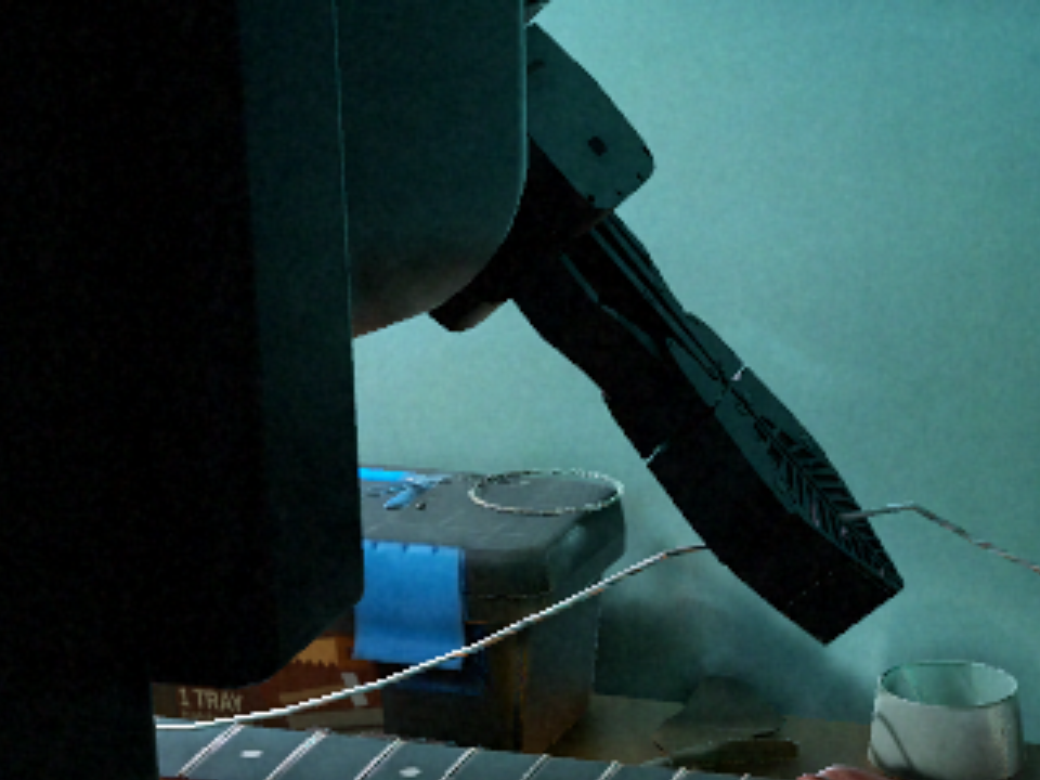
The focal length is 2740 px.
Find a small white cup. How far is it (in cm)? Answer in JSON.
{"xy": [927, 716], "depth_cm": 106.5}
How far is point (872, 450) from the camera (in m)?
1.11
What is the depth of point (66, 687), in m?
0.45
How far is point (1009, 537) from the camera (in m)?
1.10
